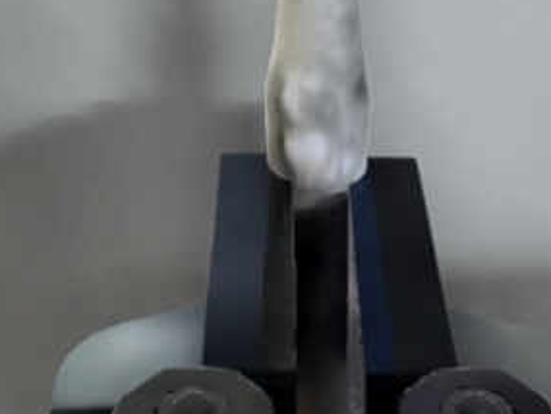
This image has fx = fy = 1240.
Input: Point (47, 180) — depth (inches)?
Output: 6.2
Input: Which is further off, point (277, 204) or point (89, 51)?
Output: point (89, 51)
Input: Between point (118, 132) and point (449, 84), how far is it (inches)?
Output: 1.6
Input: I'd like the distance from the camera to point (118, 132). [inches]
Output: 6.1
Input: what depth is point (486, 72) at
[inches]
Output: 5.8
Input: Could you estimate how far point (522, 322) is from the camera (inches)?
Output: 6.6
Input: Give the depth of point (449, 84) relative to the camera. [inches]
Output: 5.9
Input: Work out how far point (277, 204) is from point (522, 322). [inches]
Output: 2.5
